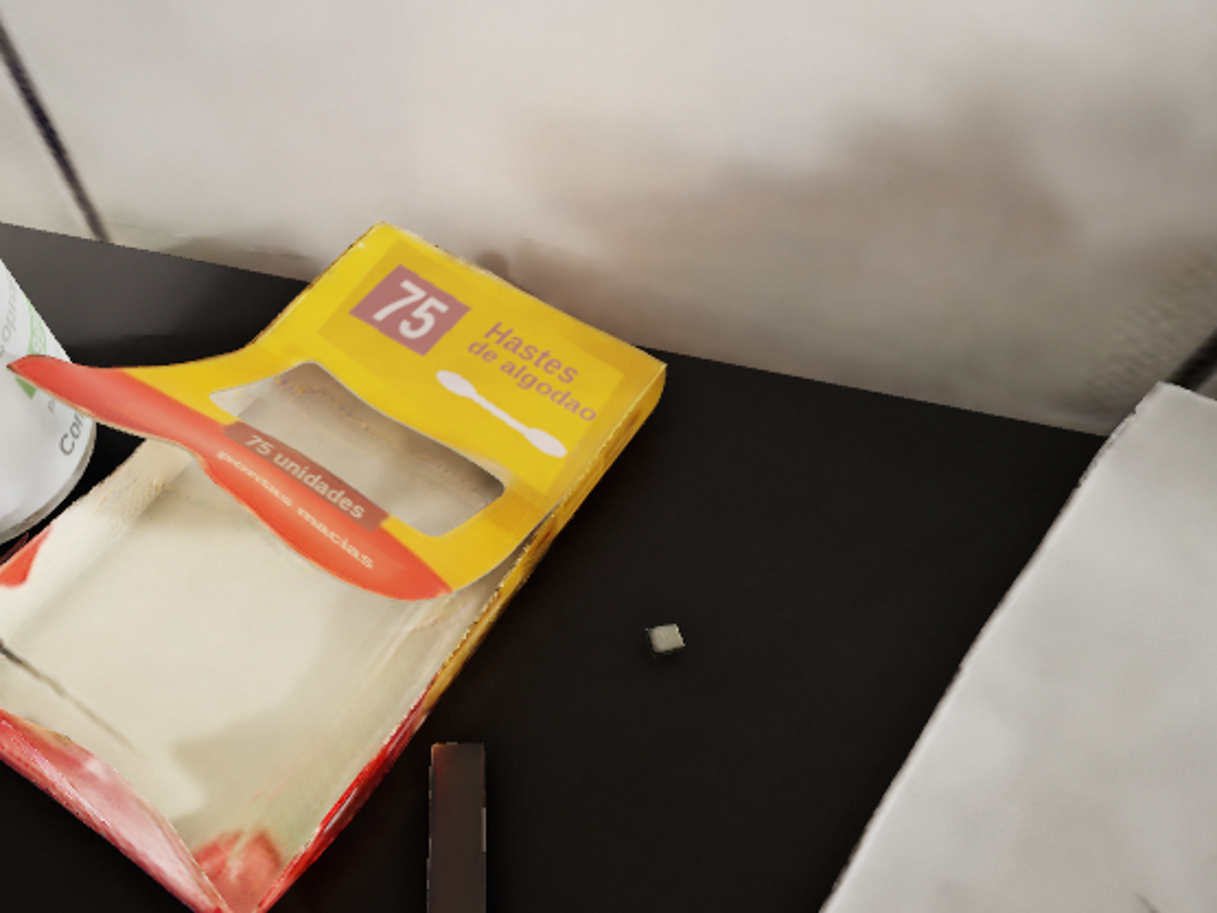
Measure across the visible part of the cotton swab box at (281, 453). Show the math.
Physical span ~ 14.6 cm
Endpoints: (37, 785), (435, 245)
Span in the image = sqrt((435 - 37)**2 + (785 - 245)**2) = 671 px
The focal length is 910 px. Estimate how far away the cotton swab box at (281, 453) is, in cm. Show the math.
Depth = focal length * physical span / span in the image = 910 * 14.6 / 671 = 19.8 cm
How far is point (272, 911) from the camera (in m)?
0.168
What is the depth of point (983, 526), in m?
0.207
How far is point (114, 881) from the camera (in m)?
0.170
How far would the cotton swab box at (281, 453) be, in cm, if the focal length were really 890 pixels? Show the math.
Depth = focal length * physical span / span in the image = 890 * 14.6 / 671 = 19.4 cm
